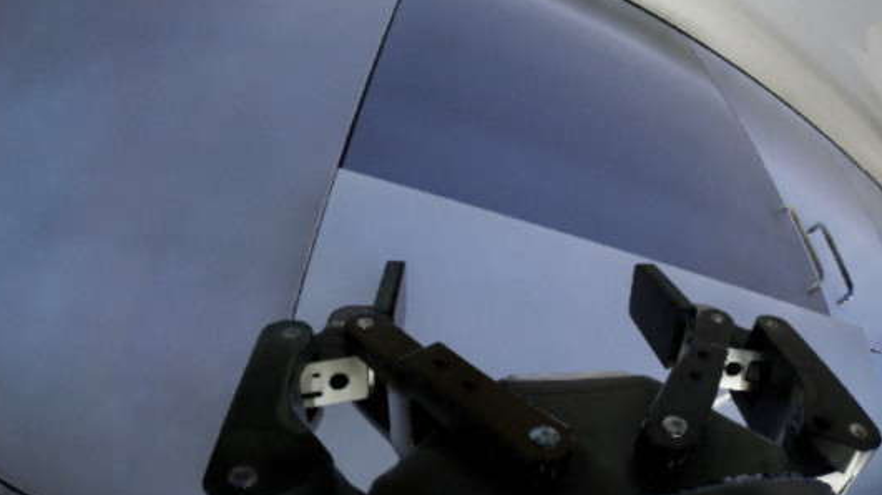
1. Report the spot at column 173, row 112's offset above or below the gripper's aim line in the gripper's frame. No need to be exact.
Up 6 cm.
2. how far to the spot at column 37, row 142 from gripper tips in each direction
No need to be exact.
Left 25 cm, up 6 cm, forward 2 cm.
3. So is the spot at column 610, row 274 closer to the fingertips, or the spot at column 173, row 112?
The spot at column 610, row 274.
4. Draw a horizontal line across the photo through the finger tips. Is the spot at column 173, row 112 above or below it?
Above.
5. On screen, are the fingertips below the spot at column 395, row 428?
No.
